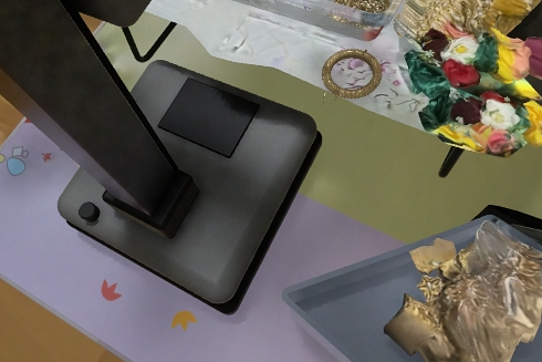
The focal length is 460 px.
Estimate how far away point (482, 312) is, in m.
0.699
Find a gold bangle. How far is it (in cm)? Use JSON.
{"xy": [326, 80], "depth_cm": 80.3}
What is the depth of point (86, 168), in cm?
78.8
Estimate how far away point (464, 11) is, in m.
0.720
